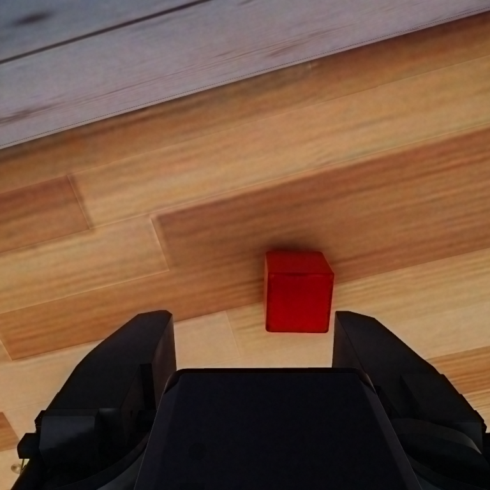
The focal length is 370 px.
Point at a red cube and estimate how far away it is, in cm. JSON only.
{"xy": [294, 310], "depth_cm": 16.5}
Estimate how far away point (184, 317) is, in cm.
19.9
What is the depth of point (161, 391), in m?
0.096
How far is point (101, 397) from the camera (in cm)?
7.5
